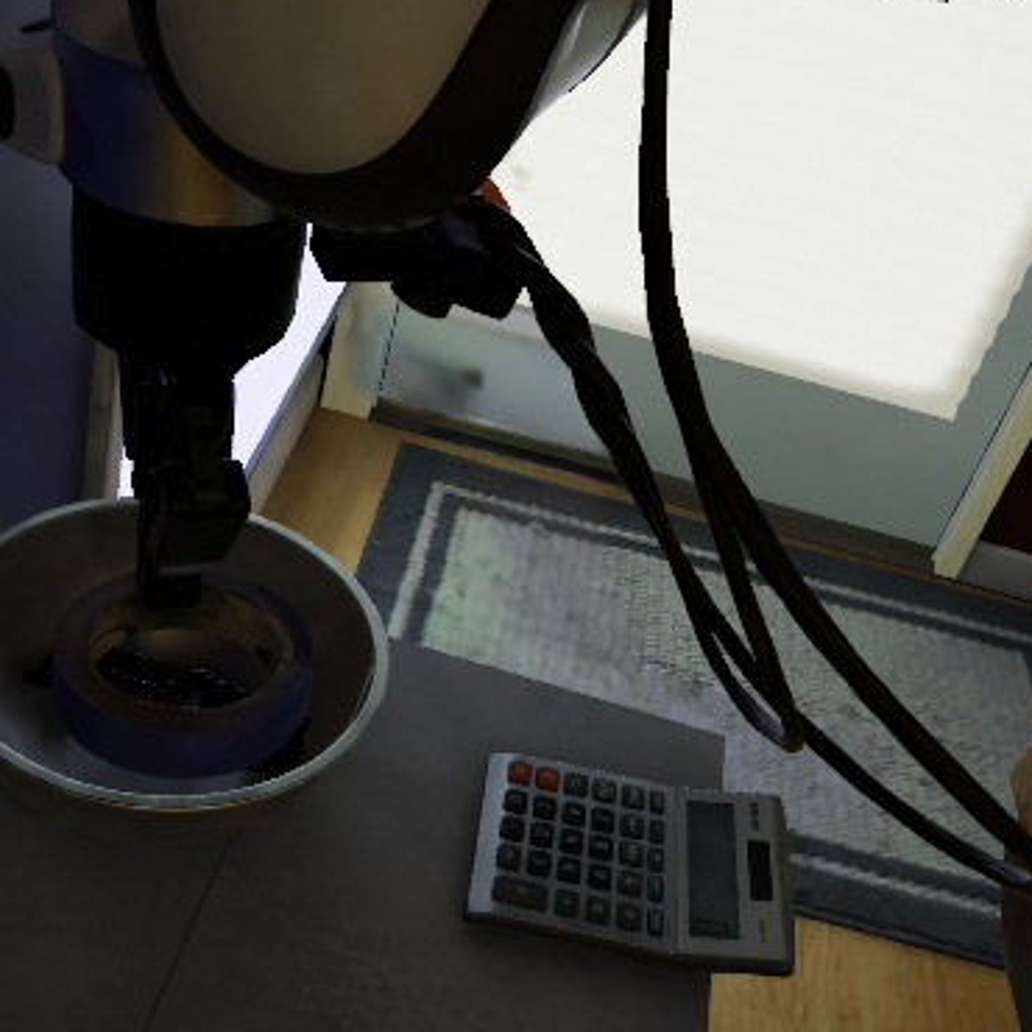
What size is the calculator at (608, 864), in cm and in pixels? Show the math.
Actual size ≈ 14.4 cm
Endpoints: (474, 843), (791, 893)
Size in the image = √((791 - 474)² + (893 - 843)²) = 321 px
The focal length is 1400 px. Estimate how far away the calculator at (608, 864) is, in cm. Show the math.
Depth = focal length × actual size / size in the image = 1400 × 14.4 / 321 = 62.8 cm
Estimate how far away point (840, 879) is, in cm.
170.6
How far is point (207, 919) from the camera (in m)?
0.592
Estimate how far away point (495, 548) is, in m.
2.100
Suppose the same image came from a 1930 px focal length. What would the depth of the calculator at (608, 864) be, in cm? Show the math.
Depth = focal length × actual size / size in the image = 1930 × 14.4 / 321 = 86.6 cm
